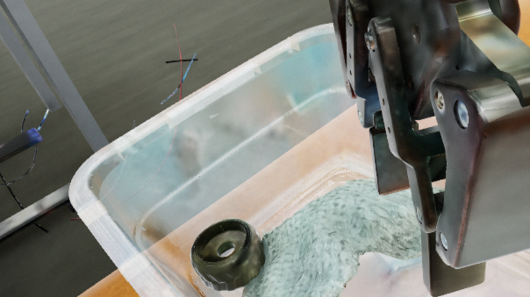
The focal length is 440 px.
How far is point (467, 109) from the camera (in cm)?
8.6
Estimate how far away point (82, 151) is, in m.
1.56
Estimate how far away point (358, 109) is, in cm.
19.8
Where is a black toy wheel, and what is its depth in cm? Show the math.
Position in the image: (213, 243)
Edge pixels: (195, 271), (260, 239)
Apparent size = √((260 − 195)² + (271 − 239)²) = 72 px
Actual size ≈ 5.7 cm
Distance = focal length × actual size ÷ apparent size = 440 × 5.7 ÷ 72 = 34.8 cm
